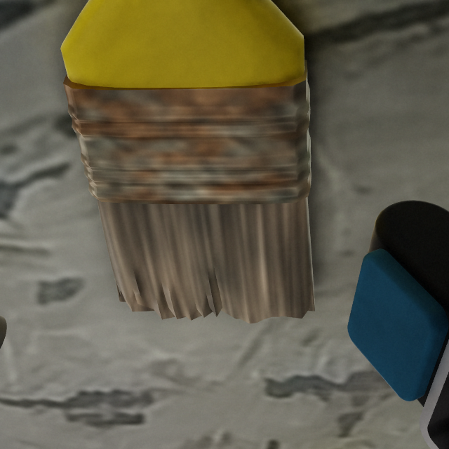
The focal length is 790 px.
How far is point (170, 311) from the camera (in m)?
0.219
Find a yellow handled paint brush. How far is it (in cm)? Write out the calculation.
Location: (231, 108)
Edge pixels: (83, 163), (310, 158)
Size in pixels = √((310 - 83)² + (163 - 158)²) = 227 px
Actual size ≈ 5.2 cm
Distance = focal length × actual size / size in pixels = 790 × 5.2 / 227 = 18.1 cm
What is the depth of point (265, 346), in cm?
24.0
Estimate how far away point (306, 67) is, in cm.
16.6
